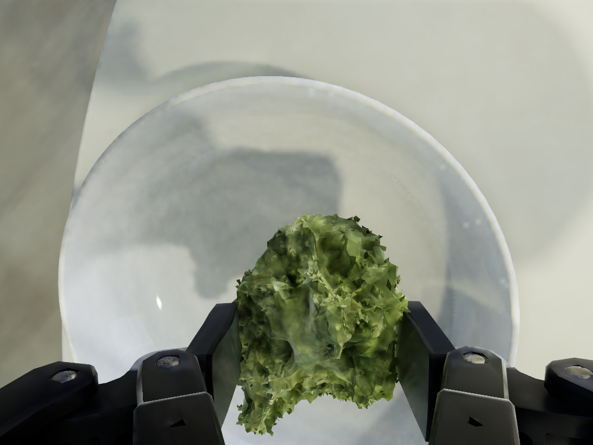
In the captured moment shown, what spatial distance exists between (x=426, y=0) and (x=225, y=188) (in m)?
0.119

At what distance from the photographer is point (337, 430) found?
223mm

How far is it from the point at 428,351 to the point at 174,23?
0.191 metres

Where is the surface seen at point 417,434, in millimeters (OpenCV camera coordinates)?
(51, 90, 201)

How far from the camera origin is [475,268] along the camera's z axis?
185mm

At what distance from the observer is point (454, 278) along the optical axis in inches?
7.77

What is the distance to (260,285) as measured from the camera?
13.2 centimetres

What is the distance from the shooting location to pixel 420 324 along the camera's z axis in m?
0.121

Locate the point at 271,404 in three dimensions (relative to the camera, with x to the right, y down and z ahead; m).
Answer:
(-0.007, 0.052, 0.138)

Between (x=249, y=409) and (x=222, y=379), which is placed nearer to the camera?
(x=222, y=379)

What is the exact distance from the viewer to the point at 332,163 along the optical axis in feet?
0.678

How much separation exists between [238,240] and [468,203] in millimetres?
108

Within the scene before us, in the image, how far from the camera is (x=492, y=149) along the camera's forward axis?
20.7cm

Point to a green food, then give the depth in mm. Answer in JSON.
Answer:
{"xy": [308, 327], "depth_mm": 125}

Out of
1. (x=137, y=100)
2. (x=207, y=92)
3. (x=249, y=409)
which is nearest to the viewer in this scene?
(x=249, y=409)

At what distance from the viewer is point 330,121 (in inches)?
7.49

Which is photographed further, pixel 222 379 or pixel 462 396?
pixel 222 379

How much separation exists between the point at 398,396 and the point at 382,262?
108 millimetres
